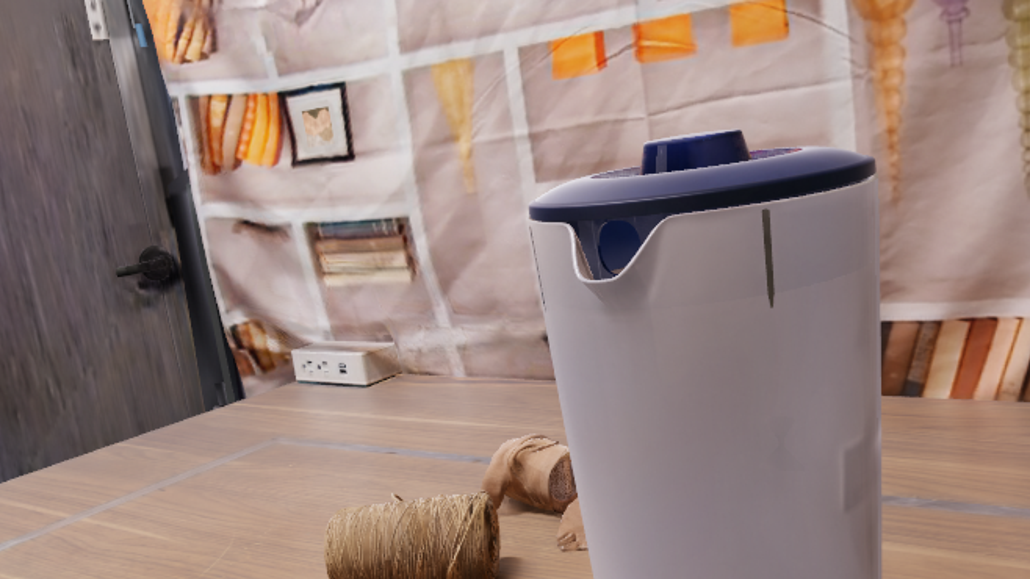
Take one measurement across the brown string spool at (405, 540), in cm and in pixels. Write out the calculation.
Actual size ≈ 12.0 cm
Opposite edges: (324, 547), (499, 534)
Size in the image = √((499 − 324)² + (547 − 534)²) = 175 px
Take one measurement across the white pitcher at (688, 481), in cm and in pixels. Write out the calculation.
Actual size ≈ 13.8 cm
Opposite edges: (577, 496), (881, 457)
Size in the image = √((881 − 577)² + (496 − 457)²) = 306 px
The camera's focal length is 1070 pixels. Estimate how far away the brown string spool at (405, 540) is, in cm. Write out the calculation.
Distance = focal length × actual size ÷ size in the image = 1070 × 12.0 ÷ 175 = 73.4 cm
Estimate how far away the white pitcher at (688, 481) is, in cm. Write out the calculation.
Distance = focal length × actual size ÷ size in the image = 1070 × 13.8 ÷ 306 = 48.3 cm
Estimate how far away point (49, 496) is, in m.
1.098
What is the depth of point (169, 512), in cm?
99.4
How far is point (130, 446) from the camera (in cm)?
125.7
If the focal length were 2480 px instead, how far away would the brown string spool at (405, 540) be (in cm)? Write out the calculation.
Distance = focal length × actual size ÷ size in the image = 2480 × 12.0 ÷ 175 = 170.1 cm
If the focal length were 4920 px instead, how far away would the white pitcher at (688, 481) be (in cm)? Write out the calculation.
Distance = focal length × actual size ÷ size in the image = 4920 × 13.8 ÷ 306 = 221.9 cm
